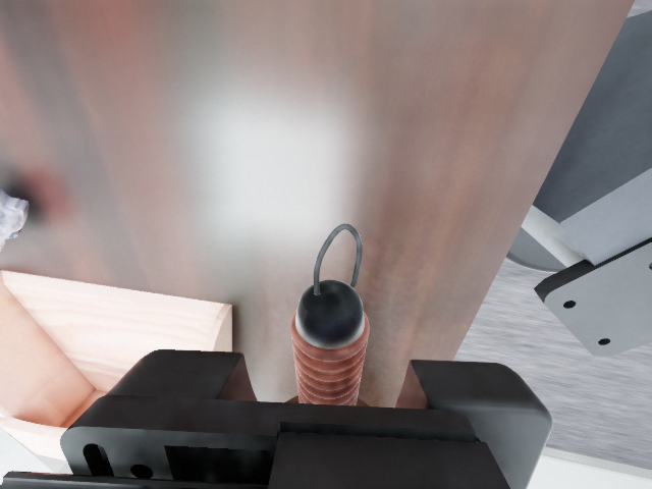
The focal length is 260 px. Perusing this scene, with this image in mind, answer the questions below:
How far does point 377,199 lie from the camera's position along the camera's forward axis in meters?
0.134

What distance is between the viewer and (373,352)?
194 millimetres

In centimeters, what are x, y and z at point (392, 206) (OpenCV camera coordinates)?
(3.5, -2.0, 13.5)

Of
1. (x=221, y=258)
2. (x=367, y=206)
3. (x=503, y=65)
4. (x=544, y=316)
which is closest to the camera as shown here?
(x=503, y=65)

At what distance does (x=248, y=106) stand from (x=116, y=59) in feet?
0.210

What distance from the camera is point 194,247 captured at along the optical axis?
169 mm

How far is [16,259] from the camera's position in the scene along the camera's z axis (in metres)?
0.202

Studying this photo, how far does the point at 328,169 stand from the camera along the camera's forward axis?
0.428 feet

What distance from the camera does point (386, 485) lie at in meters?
0.031

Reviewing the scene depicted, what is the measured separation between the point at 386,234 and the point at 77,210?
198mm

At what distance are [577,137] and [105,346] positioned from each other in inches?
15.65

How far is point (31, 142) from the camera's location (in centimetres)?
14.8

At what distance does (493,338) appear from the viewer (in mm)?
1104

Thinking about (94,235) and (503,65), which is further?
(94,235)

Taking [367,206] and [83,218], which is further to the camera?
[83,218]

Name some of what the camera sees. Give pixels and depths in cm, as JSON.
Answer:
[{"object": "broom", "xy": [329, 312], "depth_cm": 7.5}]

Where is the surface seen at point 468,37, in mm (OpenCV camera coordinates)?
(54, -78, 97)

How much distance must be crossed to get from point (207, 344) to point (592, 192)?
236mm
